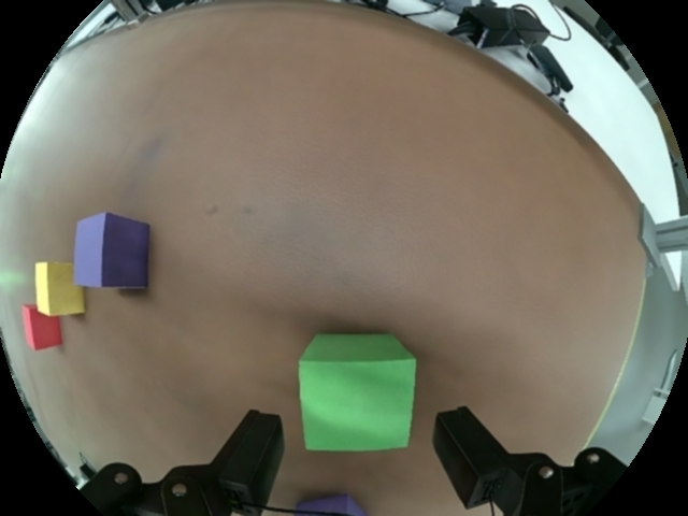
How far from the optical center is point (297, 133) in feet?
0.611

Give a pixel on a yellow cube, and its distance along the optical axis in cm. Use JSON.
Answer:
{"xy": [75, 298], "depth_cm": 16.3}

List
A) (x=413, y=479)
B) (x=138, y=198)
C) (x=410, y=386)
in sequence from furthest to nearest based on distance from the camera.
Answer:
(x=138, y=198) > (x=413, y=479) > (x=410, y=386)

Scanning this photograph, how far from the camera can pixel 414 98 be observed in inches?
7.41

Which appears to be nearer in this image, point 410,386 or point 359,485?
point 410,386

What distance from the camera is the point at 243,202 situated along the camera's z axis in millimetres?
182

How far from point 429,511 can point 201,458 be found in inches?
10.30

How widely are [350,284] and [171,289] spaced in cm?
15.9

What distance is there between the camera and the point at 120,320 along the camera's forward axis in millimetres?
176

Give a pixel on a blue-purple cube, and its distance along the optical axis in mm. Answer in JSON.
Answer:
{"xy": [117, 247], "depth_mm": 140}

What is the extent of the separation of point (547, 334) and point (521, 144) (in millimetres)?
194

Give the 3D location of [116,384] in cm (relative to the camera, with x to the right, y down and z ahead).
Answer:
(-27.2, 15.1, 17.0)

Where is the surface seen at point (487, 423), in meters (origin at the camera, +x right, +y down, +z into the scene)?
(0.137, 0.157, 0.166)

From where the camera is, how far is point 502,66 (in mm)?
194

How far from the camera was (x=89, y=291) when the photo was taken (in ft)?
0.585

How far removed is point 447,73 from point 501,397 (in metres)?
0.330

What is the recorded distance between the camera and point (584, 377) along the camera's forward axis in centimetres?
16.5

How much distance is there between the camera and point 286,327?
175 mm

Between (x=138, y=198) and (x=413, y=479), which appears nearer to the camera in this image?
(x=413, y=479)

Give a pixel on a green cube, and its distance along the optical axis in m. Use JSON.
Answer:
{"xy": [340, 403], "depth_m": 0.112}
